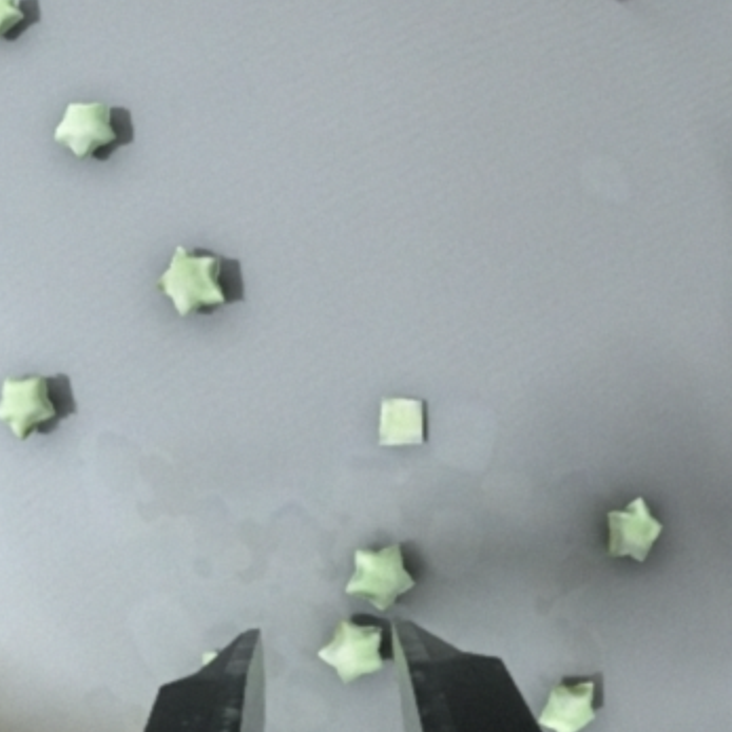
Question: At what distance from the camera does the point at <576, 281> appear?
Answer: around 6.7 in

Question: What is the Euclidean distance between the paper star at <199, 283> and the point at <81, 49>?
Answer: around 3.1 in

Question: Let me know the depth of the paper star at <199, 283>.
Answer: around 6.0 in

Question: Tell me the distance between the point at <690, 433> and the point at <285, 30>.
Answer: around 5.8 in

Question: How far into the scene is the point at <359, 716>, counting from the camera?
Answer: around 6.2 in

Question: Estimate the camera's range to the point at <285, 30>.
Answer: around 6.6 in

